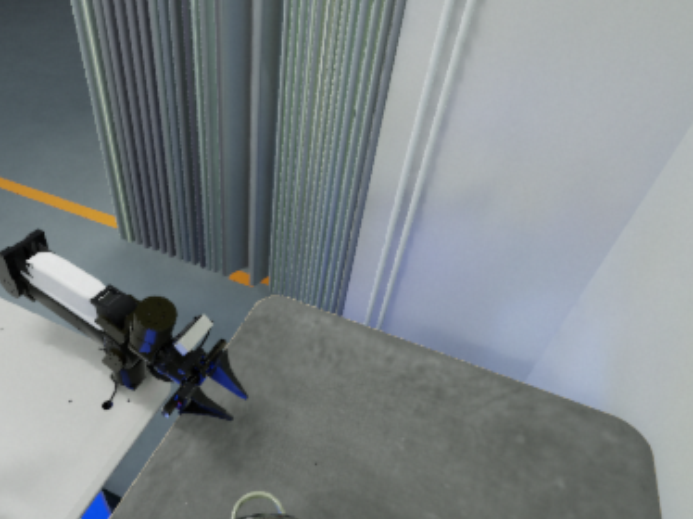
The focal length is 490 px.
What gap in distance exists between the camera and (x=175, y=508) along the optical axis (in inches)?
28.32

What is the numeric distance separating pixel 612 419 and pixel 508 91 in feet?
2.68

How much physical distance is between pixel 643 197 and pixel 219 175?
51.40 inches

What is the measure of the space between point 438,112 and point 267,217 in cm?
80.3

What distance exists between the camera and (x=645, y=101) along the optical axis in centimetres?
129.1

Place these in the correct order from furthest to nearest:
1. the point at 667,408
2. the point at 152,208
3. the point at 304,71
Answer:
the point at 152,208 > the point at 304,71 > the point at 667,408

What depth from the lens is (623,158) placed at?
1.38m

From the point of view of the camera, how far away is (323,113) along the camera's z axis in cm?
152.2

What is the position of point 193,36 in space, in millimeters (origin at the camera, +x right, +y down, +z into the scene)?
(-492, -705, 1480)

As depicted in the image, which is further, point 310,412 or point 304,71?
point 304,71

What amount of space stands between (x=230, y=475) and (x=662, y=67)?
1.27m

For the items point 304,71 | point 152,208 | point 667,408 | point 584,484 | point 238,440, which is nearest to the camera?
point 238,440

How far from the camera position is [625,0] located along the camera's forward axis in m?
1.18

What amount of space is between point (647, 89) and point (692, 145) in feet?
0.52

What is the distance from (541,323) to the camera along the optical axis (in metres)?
1.77

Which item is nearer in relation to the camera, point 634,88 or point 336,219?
point 634,88

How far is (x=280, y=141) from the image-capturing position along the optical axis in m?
1.63

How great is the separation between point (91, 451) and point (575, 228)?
1.38 metres

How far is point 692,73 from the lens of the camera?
1234 millimetres

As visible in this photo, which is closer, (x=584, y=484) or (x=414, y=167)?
(x=584, y=484)

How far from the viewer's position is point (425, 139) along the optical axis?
4.916 ft

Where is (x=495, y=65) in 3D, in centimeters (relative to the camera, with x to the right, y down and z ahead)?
(36.1, -49.4, 132.8)

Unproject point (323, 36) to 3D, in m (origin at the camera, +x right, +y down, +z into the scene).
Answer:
(-0.078, -0.628, 1.381)
